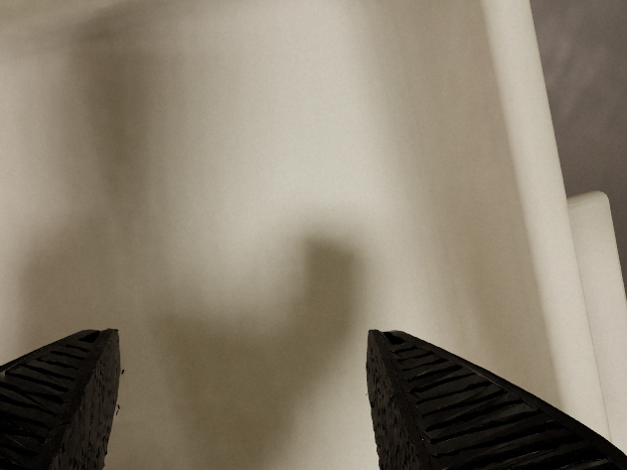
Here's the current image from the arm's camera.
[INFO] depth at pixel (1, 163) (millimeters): 265
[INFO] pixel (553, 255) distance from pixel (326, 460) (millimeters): 116
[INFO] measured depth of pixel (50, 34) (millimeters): 255
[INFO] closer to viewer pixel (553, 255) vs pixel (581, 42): pixel (553, 255)
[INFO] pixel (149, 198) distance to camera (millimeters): 272
